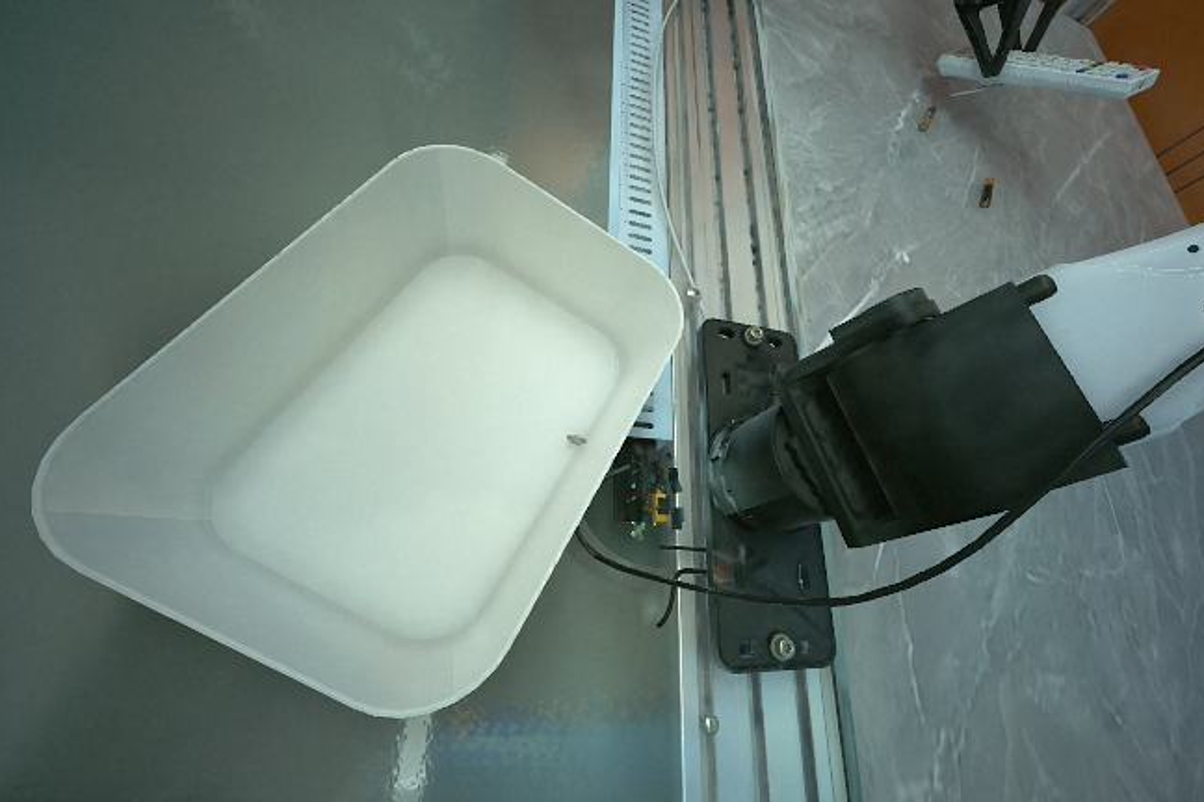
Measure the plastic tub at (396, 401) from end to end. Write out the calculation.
Real span ≈ 22.9 cm
Edge pixels: (226, 644), (494, 159)
Span in pixels = √((494 − 226)² + (644 − 159)²) = 554 px
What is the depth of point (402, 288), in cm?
26.6
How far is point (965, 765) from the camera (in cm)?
28.4
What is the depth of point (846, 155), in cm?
45.8
